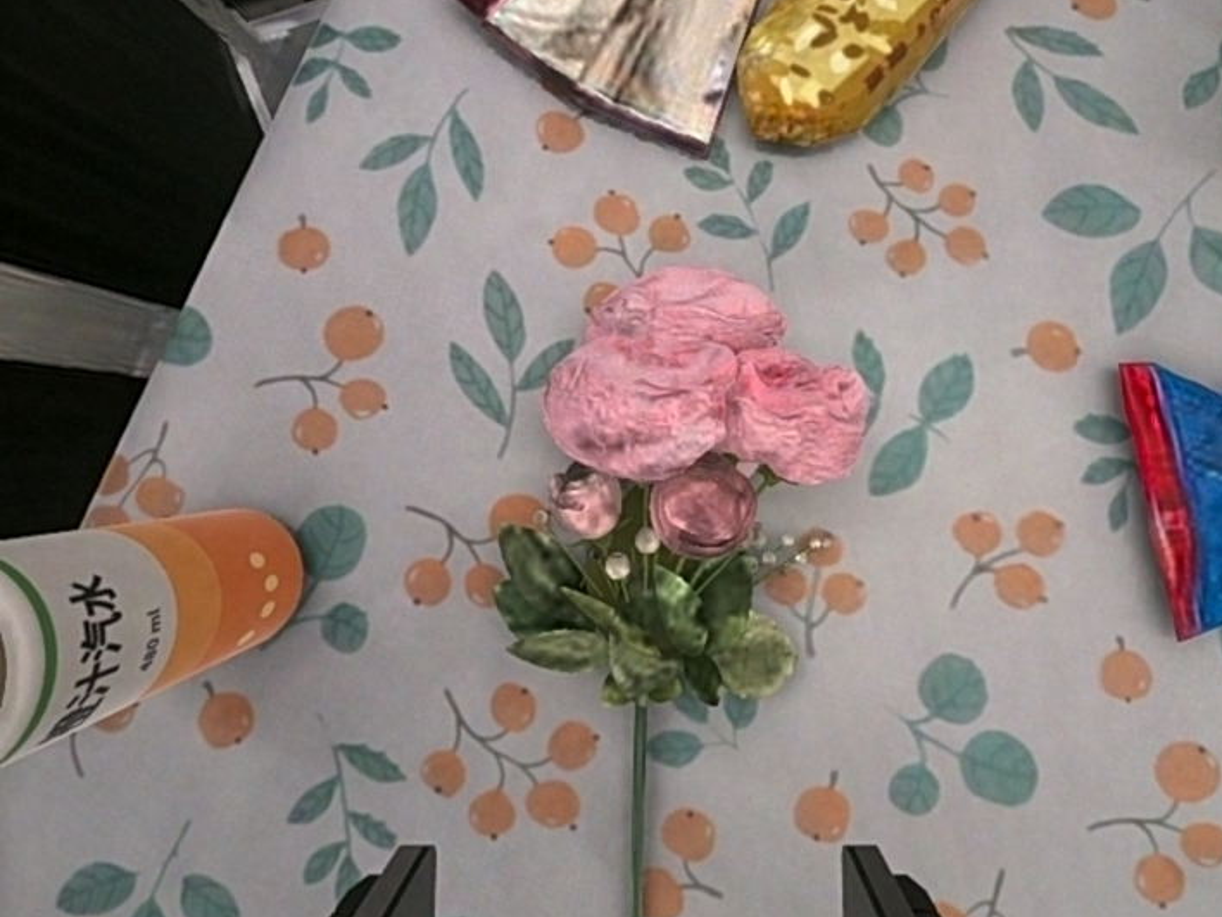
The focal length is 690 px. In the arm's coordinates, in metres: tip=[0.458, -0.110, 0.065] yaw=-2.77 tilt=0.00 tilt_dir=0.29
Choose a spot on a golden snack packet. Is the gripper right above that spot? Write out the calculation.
Golden snack packet: at (855, 66)
Where the gripper would land: (652, 668)
Error right in the picture ~ 0.094 m
Error up in the picture ~ 0.270 m
Picture right, in the arm's axes = (cos(yaw), sin(yaw)) = (cos(-2.77), sin(-2.77)) = (-0.932, -0.363)
Picture up, in the arm's axes = (-sin(yaw), cos(yaw)) = (0.363, -0.932)
Move = error right * picture right + error up * picture up = 0.094 * (-0.932, -0.363) + 0.270 * (0.363, -0.932) = (0.010, -0.286) m
Goal = tip + move = (0.458, -0.110) + (0.010, -0.286) = (0.468, -0.396) m
Distance to move = sqrt(0.010**2 + (-0.286)**2) = 0.286 m
Lined up (within 0.02 m)? 0.286 >= 0.02, so no
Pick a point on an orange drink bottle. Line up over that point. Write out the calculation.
Orange drink bottle: at (188, 591)
Where the gripper would land: (652, 668)
Error right in the picture ~ -0.164 m
Error up in the picture ~ 0.040 m
Picture right, in the arm's axes = (cos(yaw), sin(yaw)) = (cos(-2.77), sin(-2.77)) = (-0.932, -0.363)
Picture up, in the arm's axes = (-sin(yaw), cos(yaw)) = (0.363, -0.932)
Move = error right * picture right + error up * picture up = -0.164 * (-0.932, -0.363) + 0.040 * (0.363, -0.932) = (0.167, 0.022) m
Goal = tip + move = (0.458, -0.110) + (0.167, 0.022) = (0.625, -0.088) m
Distance to move = sqrt(0.167**2 + 0.022**2) = 0.168 m
Already lined up (within 0.02 m)? 0.168 >= 0.02, so no
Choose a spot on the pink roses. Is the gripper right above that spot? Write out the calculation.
Pink roses: at (648, 392)
Where the gripper would land: (652, 668)
Error right in the picture ~ 0.000 m
Error up in the picture ~ 0.110 m
Picture right, in the arm's axes = (cos(yaw), sin(yaw)) = (cos(-2.77), sin(-2.77)) = (-0.932, -0.363)
Picture up, in the arm's axes = (-sin(yaw), cos(yaw)) = (0.363, -0.932)
Move = error right * picture right + error up * picture up = 0.000 * (-0.932, -0.363) + 0.110 * (0.363, -0.932) = (0.040, -0.103) m
Goal = tip + move = (0.458, -0.110) + (0.040, -0.103) = (0.498, -0.213) m
Distance to move = sqrt(0.040**2 + (-0.103)**2) = 0.110 m
Lined up (within 0.02 m)? 0.110 >= 0.02, so no
